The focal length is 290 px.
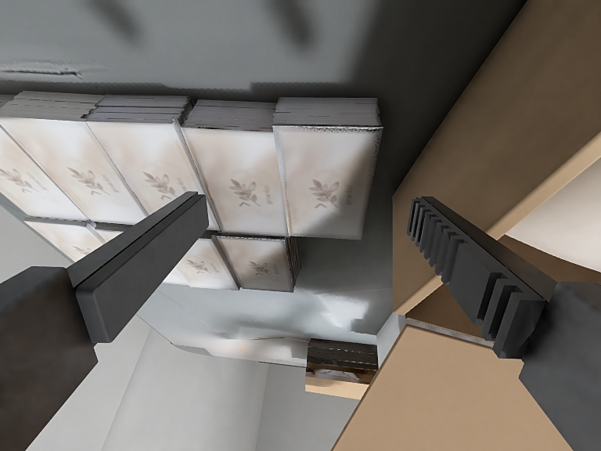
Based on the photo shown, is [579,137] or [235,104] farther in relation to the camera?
[235,104]

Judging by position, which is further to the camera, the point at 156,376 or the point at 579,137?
the point at 156,376

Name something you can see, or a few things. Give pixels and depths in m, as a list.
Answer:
- card [320, 183]: 0.165 m

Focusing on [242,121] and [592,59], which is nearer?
[592,59]

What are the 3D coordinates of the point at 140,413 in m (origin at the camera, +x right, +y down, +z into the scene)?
(-0.343, 0.404, 0.627)

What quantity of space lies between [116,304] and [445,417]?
0.634 ft

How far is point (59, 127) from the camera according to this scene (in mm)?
154

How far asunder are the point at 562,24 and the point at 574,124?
4.2 centimetres

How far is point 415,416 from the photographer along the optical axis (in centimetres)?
17.1

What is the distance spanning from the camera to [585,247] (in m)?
0.13

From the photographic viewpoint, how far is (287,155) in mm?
151

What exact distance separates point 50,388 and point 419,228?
0.09 m

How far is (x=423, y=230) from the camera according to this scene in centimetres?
8.3

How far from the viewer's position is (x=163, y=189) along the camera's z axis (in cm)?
18.5

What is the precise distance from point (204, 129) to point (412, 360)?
0.16 metres

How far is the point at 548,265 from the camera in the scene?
19.4cm

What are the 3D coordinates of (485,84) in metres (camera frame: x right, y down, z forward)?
(0.079, -0.060, 0.124)

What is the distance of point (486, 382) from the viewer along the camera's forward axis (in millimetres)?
159
